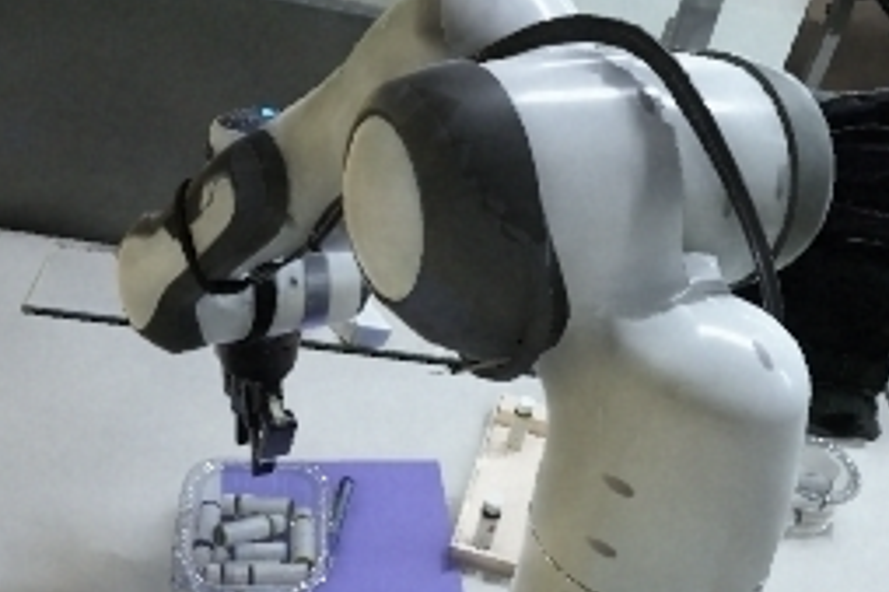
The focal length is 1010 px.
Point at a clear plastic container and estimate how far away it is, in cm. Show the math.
Pixel: (239, 530)
Edges: (175, 532), (339, 532)
Apparent size = 339 − 175 = 164 px
Actual size ≈ 16.5 cm
Depth = focal length × actual size ÷ apparent size = 1010 × 16.5 ÷ 164 = 101.6 cm
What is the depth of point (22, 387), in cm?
120.8
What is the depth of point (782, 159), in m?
0.415
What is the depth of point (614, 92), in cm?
37.4
